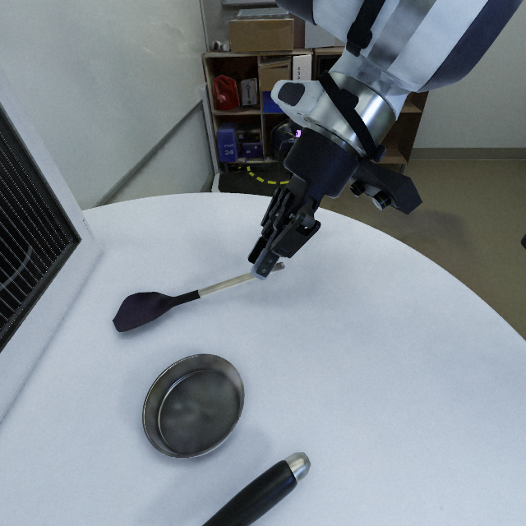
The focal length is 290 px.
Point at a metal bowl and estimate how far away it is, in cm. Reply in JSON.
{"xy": [177, 399], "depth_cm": 29.4}
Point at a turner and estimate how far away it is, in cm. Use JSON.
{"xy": [140, 309], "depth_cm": 37.0}
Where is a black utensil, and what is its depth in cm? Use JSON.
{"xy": [254, 499], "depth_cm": 20.6}
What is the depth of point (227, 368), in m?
0.303
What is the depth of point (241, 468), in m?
0.251
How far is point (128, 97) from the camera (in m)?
1.062
